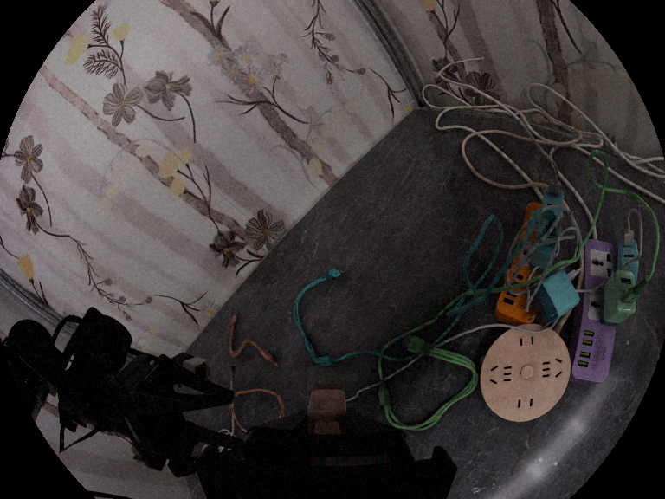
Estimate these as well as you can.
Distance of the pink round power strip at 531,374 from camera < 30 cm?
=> yes
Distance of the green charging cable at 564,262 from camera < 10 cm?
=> no
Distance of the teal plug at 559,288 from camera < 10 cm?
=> no
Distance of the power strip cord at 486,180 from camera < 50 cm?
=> yes
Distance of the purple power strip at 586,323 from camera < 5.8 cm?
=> no
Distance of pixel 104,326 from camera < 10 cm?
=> no
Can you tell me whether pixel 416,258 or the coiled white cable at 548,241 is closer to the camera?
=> the coiled white cable at 548,241
